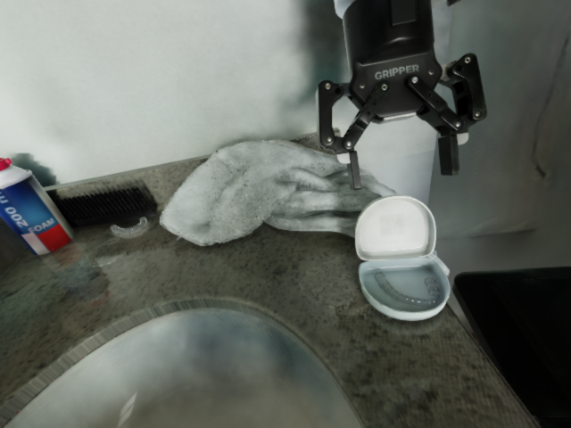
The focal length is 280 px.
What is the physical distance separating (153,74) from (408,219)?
0.40 m

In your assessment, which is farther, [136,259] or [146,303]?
[136,259]

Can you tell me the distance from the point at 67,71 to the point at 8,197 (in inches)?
7.64

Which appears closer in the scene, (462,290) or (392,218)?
(392,218)

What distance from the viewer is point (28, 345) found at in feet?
0.98

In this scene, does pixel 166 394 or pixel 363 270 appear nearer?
pixel 363 270

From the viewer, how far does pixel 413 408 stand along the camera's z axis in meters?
0.20

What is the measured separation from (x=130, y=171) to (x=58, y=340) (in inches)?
10.64

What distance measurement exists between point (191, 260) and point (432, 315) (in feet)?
0.93

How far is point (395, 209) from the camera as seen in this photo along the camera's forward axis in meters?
0.29

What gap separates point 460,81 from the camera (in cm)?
25.5

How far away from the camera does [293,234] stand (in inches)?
14.99

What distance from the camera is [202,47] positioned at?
1.306 ft

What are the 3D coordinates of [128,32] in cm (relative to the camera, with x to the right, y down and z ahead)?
(-21.1, -24.5, 38.0)

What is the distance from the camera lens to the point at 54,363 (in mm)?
276

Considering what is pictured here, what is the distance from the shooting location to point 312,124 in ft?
1.55

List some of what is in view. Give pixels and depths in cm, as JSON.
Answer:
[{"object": "white dental aligner case", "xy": [394, 237], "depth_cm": 29.9}, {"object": "clear aligner", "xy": [380, 279], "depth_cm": 28.2}, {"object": "black comb", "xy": [86, 210], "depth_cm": 47.5}, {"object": "blue shaving foam can", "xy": [17, 209], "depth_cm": 40.3}]

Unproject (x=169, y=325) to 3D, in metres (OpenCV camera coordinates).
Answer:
(-0.137, 0.130, 0.330)
